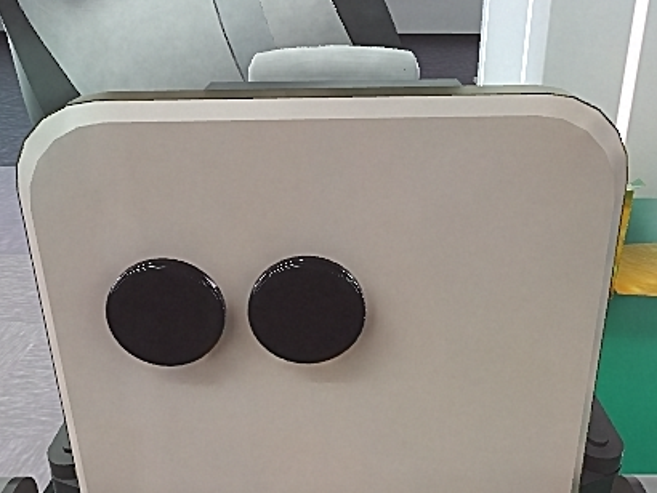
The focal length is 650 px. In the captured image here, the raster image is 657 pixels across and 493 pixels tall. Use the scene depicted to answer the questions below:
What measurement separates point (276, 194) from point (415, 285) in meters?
0.02

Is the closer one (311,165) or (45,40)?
(311,165)

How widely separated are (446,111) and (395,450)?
0.05 metres

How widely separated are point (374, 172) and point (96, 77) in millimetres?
246

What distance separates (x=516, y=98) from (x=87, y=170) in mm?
51

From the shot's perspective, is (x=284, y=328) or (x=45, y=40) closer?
(x=284, y=328)

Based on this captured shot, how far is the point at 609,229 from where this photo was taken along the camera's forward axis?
0.08m

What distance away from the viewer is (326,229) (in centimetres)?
8.0

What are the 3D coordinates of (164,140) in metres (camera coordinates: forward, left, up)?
(0.076, 0.019, 0.012)

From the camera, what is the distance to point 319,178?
7.8 centimetres

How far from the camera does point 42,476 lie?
146.4 cm

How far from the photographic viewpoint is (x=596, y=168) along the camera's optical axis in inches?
3.02

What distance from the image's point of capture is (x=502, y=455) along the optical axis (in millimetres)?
95

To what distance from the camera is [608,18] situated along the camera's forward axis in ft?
2.67

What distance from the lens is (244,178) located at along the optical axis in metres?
0.08

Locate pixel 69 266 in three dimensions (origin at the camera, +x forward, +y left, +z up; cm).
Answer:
(8.3, 3.2, -0.2)

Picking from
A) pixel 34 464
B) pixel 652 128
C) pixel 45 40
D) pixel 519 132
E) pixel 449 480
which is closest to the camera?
pixel 519 132
